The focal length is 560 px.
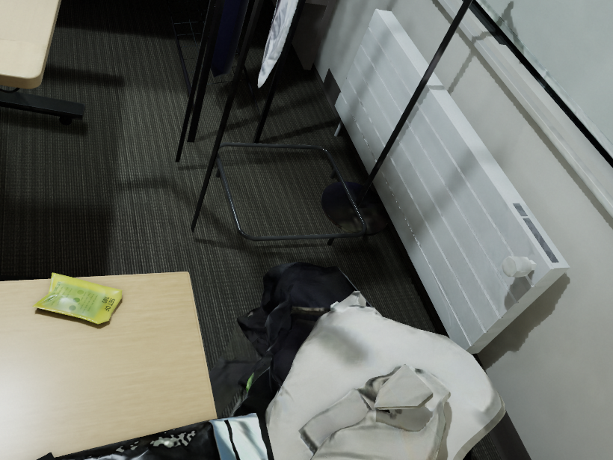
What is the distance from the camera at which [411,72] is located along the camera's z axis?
187.1cm

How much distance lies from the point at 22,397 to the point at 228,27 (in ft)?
5.278

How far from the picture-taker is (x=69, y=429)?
2.086ft

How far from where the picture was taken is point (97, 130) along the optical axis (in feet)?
6.684

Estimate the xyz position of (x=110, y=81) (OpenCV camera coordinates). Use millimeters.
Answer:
(-802, -608, 2241)

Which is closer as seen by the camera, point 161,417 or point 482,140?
point 161,417

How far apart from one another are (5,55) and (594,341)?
142.2cm

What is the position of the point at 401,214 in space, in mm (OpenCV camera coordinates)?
(330, -55, 1952)

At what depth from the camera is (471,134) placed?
1684 mm

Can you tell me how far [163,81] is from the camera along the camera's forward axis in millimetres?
2344

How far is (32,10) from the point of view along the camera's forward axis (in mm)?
1037

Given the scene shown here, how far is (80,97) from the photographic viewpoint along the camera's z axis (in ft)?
6.967

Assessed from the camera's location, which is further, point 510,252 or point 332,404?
point 510,252

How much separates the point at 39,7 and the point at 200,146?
1.111m

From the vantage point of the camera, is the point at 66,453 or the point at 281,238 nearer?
the point at 66,453

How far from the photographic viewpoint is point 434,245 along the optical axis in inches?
70.38

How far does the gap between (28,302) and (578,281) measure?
1263 millimetres
